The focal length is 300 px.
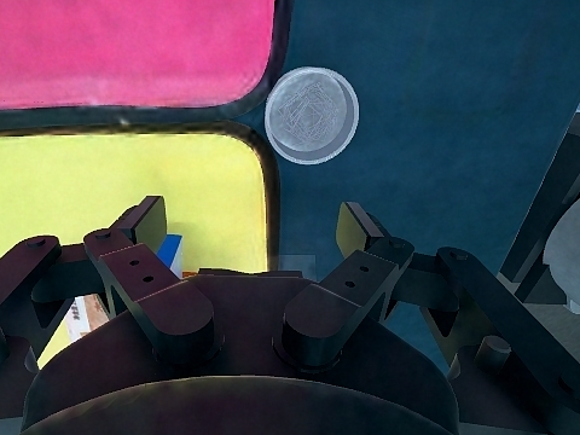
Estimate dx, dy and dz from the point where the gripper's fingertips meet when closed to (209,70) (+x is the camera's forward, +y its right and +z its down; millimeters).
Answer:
(36, -32, -91)

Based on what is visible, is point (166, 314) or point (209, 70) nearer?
point (166, 314)

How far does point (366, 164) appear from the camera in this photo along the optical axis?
0.779 ft

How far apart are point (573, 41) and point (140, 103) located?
0.282m

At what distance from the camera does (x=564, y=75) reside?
0.726 ft

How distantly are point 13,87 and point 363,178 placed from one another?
0.248 meters

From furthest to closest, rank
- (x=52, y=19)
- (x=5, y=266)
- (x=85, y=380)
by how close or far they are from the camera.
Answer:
(x=52, y=19) → (x=5, y=266) → (x=85, y=380)

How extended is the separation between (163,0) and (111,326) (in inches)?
7.30

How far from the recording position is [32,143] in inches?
7.77

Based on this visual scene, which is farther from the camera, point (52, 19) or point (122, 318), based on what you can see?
point (52, 19)

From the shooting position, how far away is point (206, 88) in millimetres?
195

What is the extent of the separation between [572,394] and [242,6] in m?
0.209

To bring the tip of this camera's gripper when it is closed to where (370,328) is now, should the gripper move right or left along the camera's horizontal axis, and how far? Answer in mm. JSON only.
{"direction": "right", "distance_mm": 38}

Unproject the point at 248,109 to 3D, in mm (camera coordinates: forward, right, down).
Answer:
(204, -29, -73)

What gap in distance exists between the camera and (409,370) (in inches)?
2.50

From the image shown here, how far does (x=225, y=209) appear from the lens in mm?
240

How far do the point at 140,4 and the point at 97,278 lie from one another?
16.2 cm

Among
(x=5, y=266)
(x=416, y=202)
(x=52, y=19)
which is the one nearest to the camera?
(x=5, y=266)

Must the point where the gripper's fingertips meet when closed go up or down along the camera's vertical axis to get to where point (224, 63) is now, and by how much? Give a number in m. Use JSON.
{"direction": "up", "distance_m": 0.095}

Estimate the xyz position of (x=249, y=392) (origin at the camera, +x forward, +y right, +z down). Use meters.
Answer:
(0.027, -0.004, 0.016)

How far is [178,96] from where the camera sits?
7.66 inches

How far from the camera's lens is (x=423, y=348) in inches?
14.07

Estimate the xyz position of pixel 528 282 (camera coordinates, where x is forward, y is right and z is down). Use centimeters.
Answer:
(31.3, 22.6, 6.2)

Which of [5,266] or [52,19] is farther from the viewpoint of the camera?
[52,19]

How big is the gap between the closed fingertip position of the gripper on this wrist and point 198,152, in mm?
89

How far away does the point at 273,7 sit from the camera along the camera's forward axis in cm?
17.8

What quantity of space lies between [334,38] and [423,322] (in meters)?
0.287
